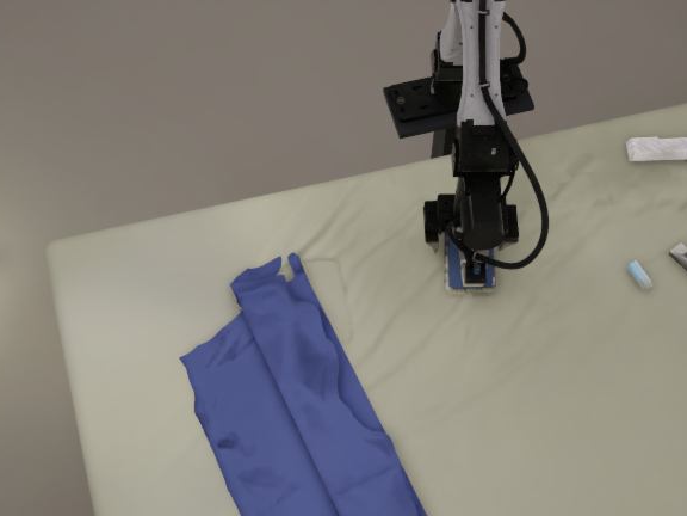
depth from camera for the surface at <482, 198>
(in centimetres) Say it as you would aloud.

two hundred twenty-eight centimetres

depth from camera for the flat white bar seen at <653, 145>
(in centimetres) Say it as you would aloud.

two hundred fifty-nine centimetres

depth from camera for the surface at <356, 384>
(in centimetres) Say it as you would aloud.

two hundred thirty-eight centimetres

